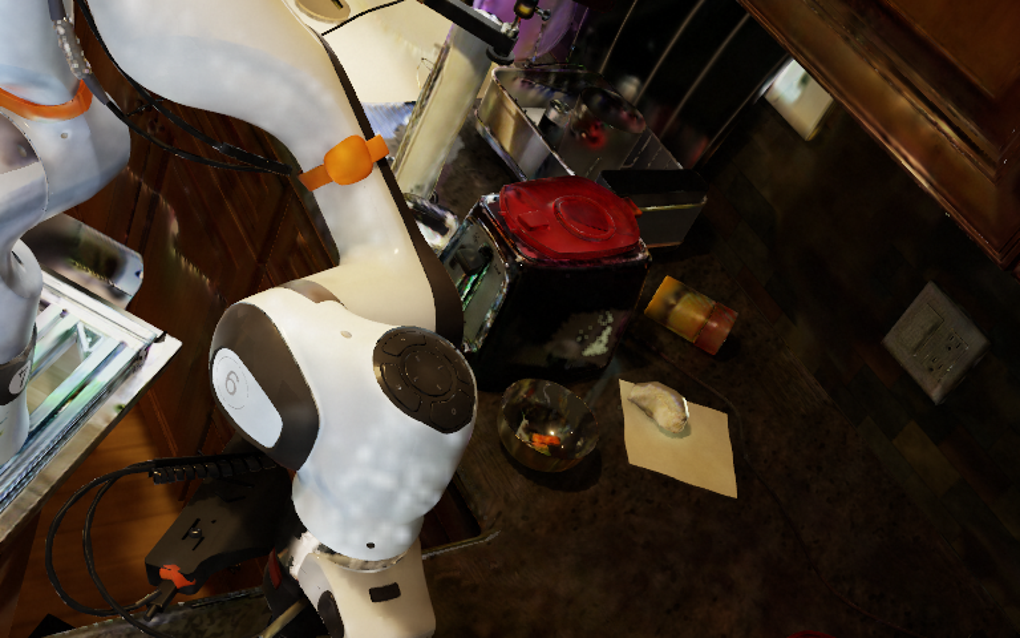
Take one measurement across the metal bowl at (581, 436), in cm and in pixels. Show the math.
Physical span ≈ 12.3 cm
Edges: (507, 388), (580, 461)
Span in pixels = sqrt((580 - 507)^2 + (461 - 388)^2) = 103 px
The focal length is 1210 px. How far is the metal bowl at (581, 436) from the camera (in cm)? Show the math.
Depth = focal length * physical span / span in pixels = 1210 * 12.3 / 103 = 144.5 cm
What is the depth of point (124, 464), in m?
2.31
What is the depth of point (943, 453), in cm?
159.1
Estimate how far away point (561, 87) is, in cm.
191.4
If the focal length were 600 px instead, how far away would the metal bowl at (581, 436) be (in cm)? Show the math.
Depth = focal length * physical span / span in pixels = 600 * 12.3 / 103 = 71.7 cm
